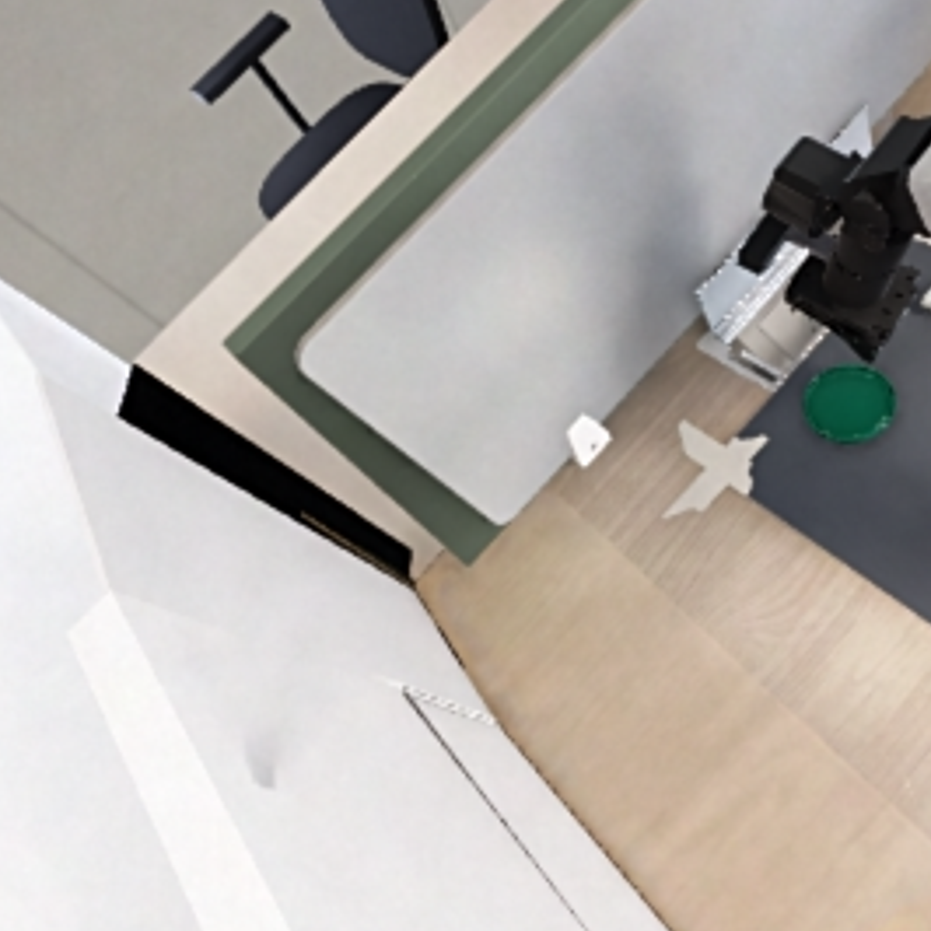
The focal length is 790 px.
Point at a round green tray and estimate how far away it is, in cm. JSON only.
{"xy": [831, 397], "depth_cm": 84.4}
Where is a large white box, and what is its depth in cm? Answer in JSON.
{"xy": [246, 691], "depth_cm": 42.8}
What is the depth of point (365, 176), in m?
1.313
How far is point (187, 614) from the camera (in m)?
0.449
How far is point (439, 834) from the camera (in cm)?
47.1
